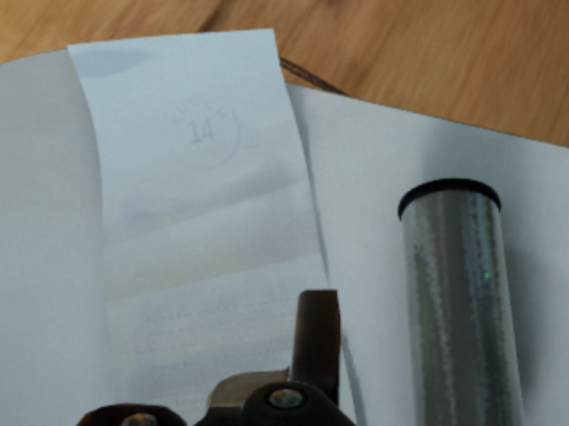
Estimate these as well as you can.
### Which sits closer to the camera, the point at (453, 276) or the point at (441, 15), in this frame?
Closer: the point at (453, 276)

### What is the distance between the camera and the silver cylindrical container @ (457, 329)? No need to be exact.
Somewhere near 25 centimeters.

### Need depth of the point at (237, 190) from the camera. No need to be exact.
33 centimeters from the camera.

